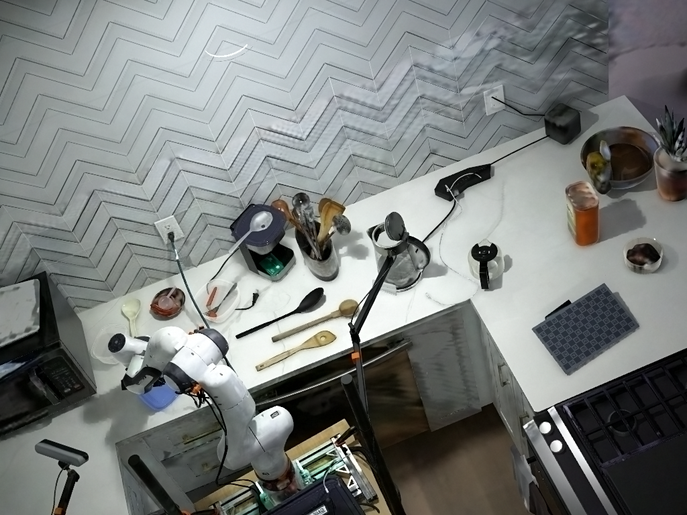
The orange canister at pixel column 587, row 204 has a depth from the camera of 3.3m.
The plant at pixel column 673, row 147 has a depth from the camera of 3.4m.
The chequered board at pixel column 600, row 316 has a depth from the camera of 3.2m.
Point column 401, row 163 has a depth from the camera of 3.8m.
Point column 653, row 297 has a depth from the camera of 3.3m.
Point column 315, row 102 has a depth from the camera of 3.4m.
